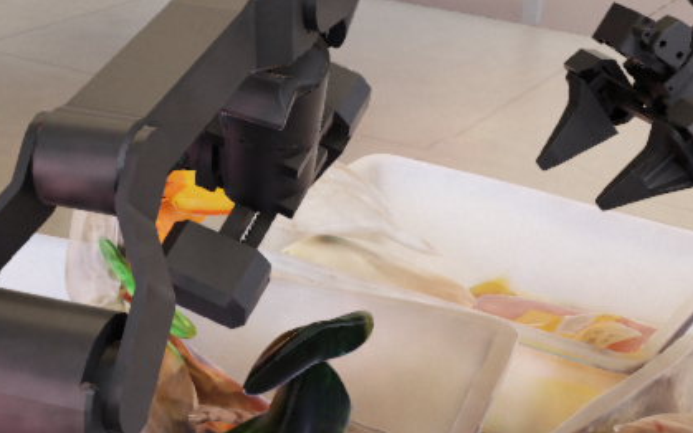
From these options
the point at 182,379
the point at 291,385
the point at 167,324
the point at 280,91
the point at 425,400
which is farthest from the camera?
the point at 425,400

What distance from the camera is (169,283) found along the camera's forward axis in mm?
584

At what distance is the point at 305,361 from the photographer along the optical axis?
0.93 m

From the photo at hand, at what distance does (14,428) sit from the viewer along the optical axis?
55.0cm

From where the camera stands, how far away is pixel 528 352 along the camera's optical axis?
1.23m

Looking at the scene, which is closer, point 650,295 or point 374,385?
point 374,385

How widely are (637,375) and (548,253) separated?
373 mm

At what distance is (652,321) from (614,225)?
102 mm

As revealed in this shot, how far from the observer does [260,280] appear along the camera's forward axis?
0.83 metres

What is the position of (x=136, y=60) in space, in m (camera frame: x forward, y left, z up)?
(0.627, 0.089, 0.066)

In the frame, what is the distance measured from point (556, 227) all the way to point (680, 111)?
1.525 ft

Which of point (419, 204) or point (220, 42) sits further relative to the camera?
point (419, 204)

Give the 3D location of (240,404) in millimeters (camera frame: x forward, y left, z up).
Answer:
(1096, 78, -139)

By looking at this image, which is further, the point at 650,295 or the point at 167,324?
the point at 650,295

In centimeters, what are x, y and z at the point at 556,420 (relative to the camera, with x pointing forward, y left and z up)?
(124.4, -17.7, -17.2)

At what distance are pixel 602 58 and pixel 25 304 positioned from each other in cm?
69.3

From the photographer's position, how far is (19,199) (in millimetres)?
577

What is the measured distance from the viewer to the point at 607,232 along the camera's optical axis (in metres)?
1.48

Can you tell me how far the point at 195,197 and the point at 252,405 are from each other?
0.17 m

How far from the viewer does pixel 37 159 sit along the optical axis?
1.879 ft

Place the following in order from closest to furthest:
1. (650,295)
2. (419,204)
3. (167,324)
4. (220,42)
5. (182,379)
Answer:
(167,324) < (220,42) < (182,379) < (650,295) < (419,204)

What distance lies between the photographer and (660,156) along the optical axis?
1.06m

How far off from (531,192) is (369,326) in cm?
59.8
